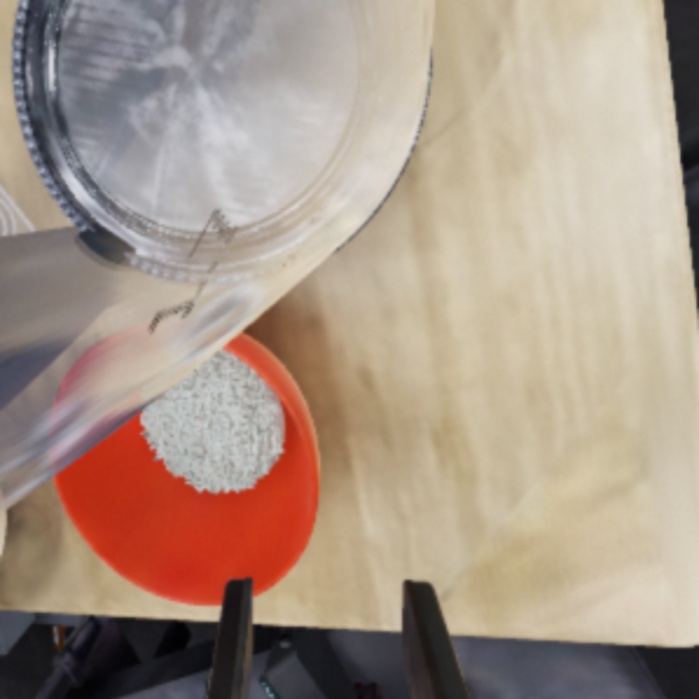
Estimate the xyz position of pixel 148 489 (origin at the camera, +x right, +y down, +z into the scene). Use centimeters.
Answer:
(-9.5, 5.5, 22.0)

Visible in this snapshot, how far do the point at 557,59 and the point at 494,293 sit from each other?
91 mm

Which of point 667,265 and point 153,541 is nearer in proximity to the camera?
point 667,265

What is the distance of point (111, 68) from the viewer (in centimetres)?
13.1

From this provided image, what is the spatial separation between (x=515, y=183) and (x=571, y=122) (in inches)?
1.14

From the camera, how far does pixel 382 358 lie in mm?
209

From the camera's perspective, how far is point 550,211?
0.579 ft

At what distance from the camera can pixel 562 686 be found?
369 mm

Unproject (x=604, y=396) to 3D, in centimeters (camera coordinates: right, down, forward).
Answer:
(9.7, 0.9, 20.5)

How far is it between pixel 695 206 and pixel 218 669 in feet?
3.333

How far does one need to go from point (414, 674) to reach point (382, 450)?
0.106 metres

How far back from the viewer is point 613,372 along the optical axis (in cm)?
20.1

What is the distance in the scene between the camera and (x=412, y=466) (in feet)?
0.748

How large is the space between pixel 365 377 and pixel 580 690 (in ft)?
0.893

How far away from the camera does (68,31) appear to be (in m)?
0.127

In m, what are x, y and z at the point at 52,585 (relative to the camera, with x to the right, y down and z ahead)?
(-0.176, 0.123, 0.287)

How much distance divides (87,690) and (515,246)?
0.524 metres

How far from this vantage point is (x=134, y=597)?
0.281 m

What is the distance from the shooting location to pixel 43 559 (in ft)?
0.923

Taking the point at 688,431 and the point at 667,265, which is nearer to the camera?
the point at 667,265
